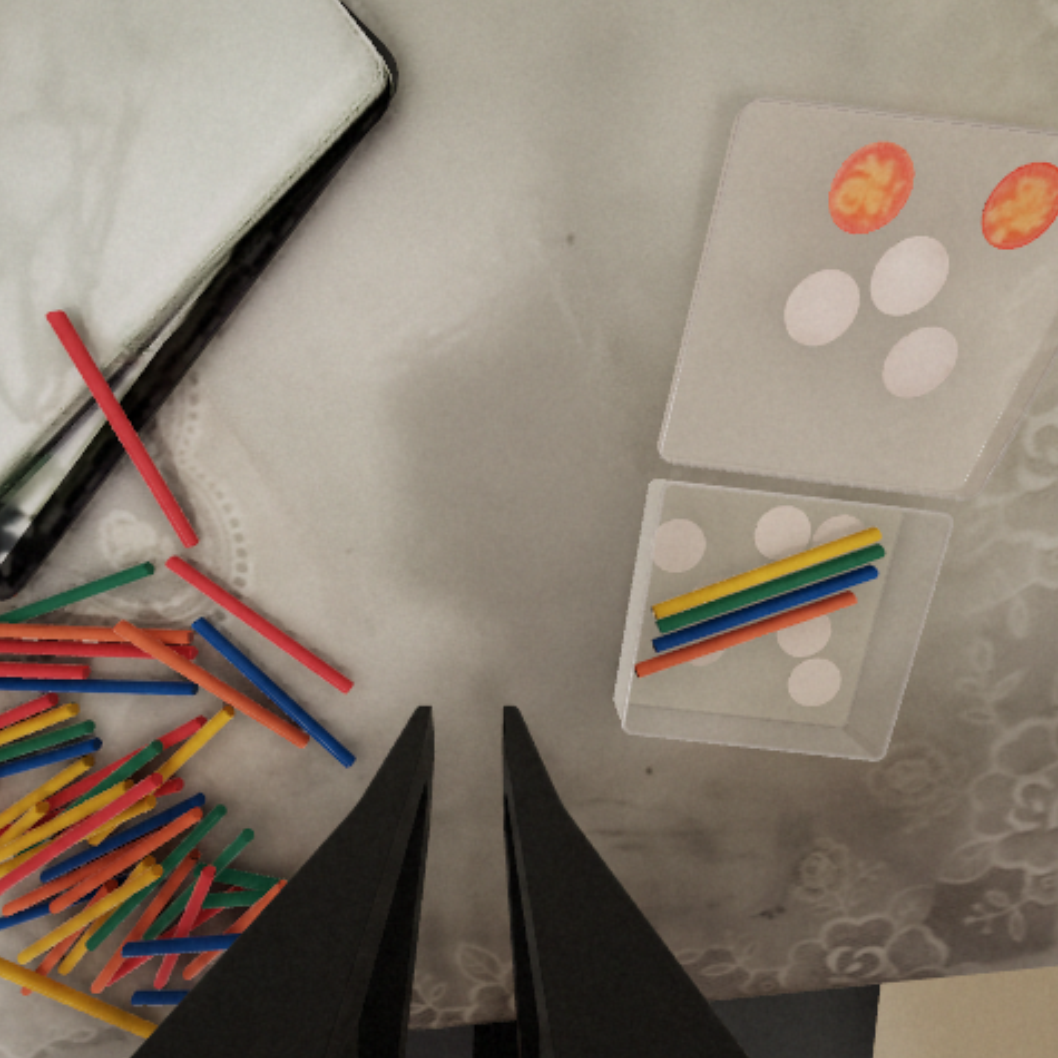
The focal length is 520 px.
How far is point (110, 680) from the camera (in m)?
0.186
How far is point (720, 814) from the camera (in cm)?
19.6
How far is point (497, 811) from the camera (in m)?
0.198
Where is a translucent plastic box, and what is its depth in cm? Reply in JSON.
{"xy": [887, 268], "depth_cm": 13.4}
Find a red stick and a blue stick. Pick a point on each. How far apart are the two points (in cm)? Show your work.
Red stick: at (248, 613), depth ≈ 17.8 cm
Blue stick: at (136, 831), depth ≈ 19.7 cm
Gap in the image plane ≈ 9.9 cm
Depth gap = 19.7 - 17.8 = 1.9 cm
Total distance = √(gap in the image plane² + depth gap²) = √(9.9² + 1.9²) = 10.1 cm
